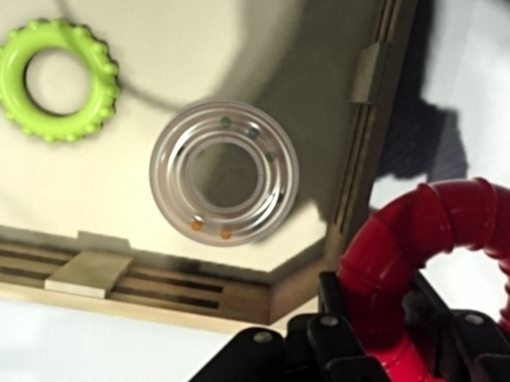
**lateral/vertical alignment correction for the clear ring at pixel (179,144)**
3.5 inches left; 1.9 inches up

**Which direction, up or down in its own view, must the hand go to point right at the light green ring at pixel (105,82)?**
up

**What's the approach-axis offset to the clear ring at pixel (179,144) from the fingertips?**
~3.1 inches

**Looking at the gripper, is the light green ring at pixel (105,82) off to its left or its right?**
left

